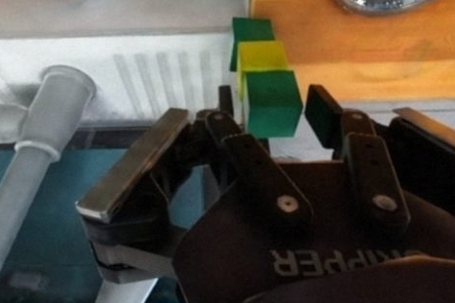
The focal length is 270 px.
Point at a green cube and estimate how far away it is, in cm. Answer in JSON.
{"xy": [280, 89], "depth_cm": 15.4}
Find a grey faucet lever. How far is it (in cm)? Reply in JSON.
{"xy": [2, 120], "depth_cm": 20.9}
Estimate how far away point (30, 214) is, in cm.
20.5
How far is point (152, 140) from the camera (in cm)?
9.7
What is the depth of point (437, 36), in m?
0.21
